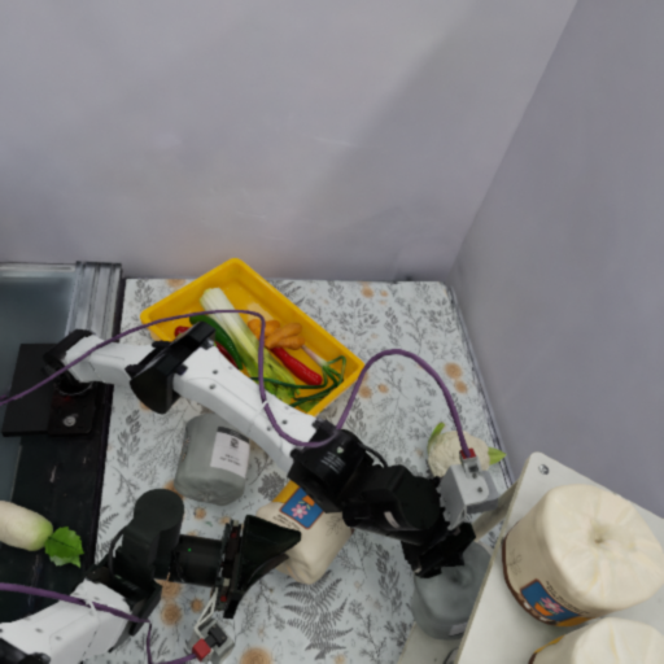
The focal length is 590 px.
Input: I'd like the distance from the camera to the white radish at (12, 523).
1: 1.220 m
2: 2.463 m
3: 1.734 m
4: 0.859 m
Output: 4
Input: Checking: how far is the beige paper roll at (576, 547) from my camera right now?
1: 0.535 m
2: 0.287 m
Output: 1
Input: What distance separates the orange vegetable at (283, 339) from the camera?
1: 2.075 m
2: 0.640 m
3: 0.356 m
4: 1.153 m
Output: 4
Input: What's the camera's distance to the gray paper roll at (201, 468)?
1: 0.904 m
2: 1.411 m
Output: 1
Input: which is deeper the spring onion at (330, 370) or point (317, 568)
1: the spring onion at (330, 370)
2: point (317, 568)
Output: 1
Input: Is the red chilli at (297, 367) less than 0.85 m away from where the picture was taken?
1: No
2: Yes
Output: 1
